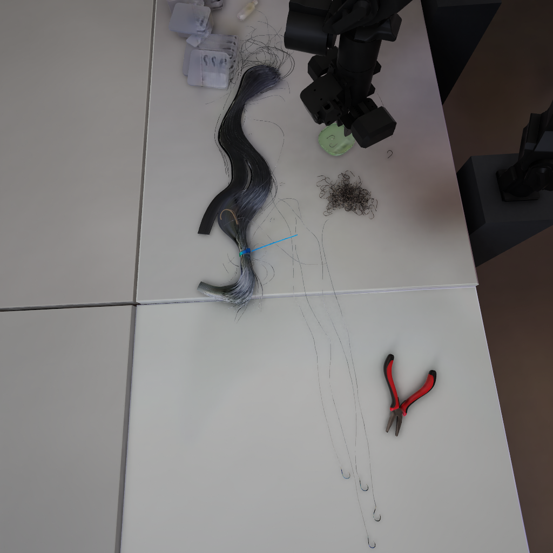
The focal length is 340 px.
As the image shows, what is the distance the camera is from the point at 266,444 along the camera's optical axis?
54.5cm

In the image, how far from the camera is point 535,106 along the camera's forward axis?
1.536 meters

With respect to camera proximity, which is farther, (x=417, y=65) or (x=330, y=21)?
(x=417, y=65)

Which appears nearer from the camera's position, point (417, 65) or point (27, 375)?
point (27, 375)

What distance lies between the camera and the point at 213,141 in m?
0.688

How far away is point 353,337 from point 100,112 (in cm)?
67.8

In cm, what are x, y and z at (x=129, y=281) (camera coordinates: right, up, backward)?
(-26.2, -0.9, -61.3)

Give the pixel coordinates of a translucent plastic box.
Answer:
[230,46]

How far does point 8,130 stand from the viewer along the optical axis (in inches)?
27.91

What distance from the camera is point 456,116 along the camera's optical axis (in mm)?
1536

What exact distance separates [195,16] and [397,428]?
2.941ft

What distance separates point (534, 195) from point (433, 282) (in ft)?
0.837

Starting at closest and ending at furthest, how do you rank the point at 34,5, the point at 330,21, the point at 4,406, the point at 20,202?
1. the point at 330,21
2. the point at 4,406
3. the point at 20,202
4. the point at 34,5

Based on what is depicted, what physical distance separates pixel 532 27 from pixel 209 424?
2254 mm

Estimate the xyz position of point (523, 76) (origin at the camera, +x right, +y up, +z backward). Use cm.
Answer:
(113.8, 92.2, -158.0)

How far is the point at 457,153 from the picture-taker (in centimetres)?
148.7

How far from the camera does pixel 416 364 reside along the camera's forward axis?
0.569 metres

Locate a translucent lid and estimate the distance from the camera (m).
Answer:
(219,63), 0.719 m

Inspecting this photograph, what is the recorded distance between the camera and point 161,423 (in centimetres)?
55.9
